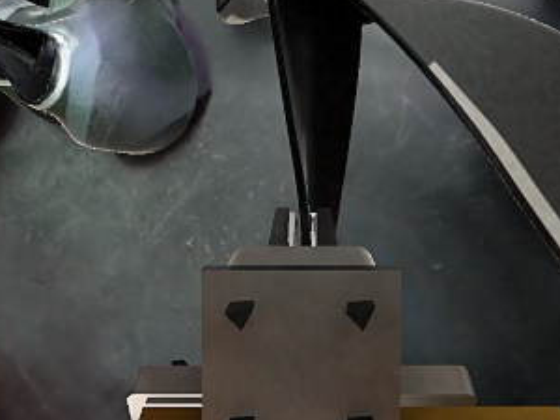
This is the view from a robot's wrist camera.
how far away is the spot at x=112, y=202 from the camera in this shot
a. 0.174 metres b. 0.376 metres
b. 0.376 metres

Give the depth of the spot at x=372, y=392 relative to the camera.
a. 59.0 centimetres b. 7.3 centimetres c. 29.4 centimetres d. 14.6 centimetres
b. 7.3 centimetres

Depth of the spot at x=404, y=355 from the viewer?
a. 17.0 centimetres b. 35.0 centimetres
b. 35.0 centimetres

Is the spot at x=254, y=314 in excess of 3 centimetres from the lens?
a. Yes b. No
a. Yes

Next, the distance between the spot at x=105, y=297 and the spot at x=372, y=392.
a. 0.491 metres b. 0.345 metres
b. 0.345 metres

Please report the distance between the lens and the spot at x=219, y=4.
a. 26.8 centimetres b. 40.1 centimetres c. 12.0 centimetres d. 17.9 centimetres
a. 26.8 centimetres

